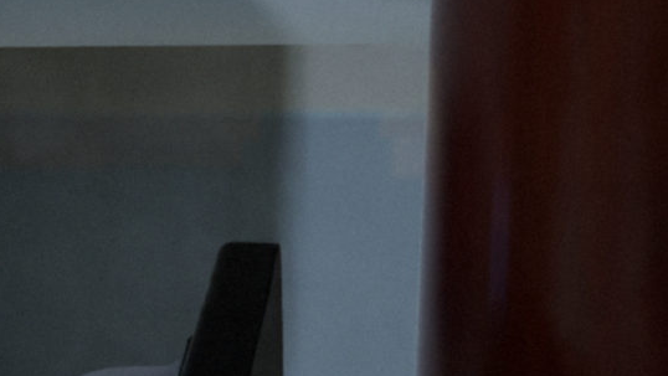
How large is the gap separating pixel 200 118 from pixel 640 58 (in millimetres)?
292

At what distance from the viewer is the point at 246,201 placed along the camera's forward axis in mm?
421

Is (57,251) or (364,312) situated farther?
(57,251)

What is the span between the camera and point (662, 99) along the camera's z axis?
14.5 cm

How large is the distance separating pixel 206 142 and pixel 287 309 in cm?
5.9

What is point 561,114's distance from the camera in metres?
0.15

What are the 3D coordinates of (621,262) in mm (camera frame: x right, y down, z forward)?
(31, 8, 145)

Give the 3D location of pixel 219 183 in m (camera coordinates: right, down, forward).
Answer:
(-0.036, -0.002, 0.424)

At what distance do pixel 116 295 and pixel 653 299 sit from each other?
30.5 cm

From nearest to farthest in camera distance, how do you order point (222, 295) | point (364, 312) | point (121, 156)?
point (222, 295) → point (364, 312) → point (121, 156)

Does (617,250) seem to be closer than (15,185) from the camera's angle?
Yes

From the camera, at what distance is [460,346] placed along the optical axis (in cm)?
15.9

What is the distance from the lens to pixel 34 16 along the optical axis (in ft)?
1.32

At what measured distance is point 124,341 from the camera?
42.7 centimetres

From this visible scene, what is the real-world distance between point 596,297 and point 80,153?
31.3 centimetres

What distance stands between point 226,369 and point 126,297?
0.31m

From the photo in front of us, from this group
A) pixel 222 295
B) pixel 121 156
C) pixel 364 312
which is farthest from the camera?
pixel 121 156

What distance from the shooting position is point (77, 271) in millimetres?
434

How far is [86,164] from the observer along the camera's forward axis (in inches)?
17.21

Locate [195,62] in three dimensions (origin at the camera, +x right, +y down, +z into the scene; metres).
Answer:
(-0.044, -0.040, 0.431)

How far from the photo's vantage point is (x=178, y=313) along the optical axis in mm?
423

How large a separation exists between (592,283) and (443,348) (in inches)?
0.94
